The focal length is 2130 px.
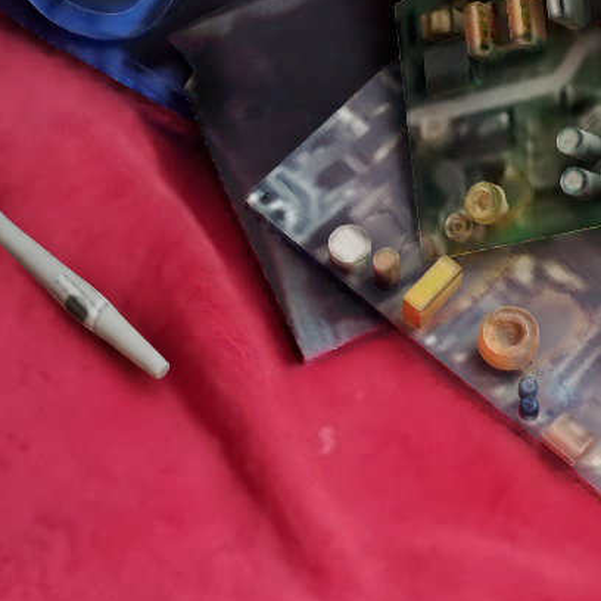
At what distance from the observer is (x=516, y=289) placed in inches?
25.15

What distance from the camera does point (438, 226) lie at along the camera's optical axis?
2.102 feet

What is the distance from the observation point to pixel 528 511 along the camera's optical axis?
2.006 feet

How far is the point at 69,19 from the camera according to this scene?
0.677 m

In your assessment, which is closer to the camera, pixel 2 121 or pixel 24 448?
pixel 24 448

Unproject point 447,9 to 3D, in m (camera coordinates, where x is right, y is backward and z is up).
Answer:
(0.044, -0.637, 0.087)

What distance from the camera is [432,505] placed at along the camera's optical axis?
0.614 metres

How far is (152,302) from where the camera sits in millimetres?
646

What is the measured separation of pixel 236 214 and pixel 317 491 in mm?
96

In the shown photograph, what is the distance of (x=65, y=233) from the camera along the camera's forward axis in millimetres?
655

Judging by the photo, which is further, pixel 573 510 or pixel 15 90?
pixel 15 90

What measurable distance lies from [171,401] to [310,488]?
2.08 inches

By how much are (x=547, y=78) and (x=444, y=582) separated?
150 mm

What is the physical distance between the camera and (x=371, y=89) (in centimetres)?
66.8

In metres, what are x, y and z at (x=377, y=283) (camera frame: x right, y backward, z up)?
(0.023, -0.638, 0.005)

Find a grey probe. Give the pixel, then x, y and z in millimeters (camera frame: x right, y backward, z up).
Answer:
(40, 264), at (-78, -647, 11)

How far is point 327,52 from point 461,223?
82 millimetres

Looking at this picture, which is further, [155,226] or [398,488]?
[155,226]
